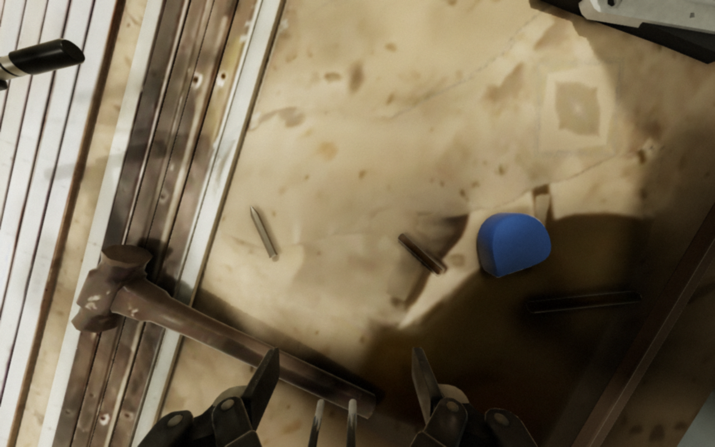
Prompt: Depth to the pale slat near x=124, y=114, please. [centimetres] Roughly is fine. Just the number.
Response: 24

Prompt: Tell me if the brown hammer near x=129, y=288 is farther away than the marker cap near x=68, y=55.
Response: Yes.

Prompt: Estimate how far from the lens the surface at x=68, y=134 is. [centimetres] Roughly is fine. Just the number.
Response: 25

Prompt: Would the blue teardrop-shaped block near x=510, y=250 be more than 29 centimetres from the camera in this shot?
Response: No.

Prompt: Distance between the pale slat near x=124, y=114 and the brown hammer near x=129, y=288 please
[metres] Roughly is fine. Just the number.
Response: 0.19

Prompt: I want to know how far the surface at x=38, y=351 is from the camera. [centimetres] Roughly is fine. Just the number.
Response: 28

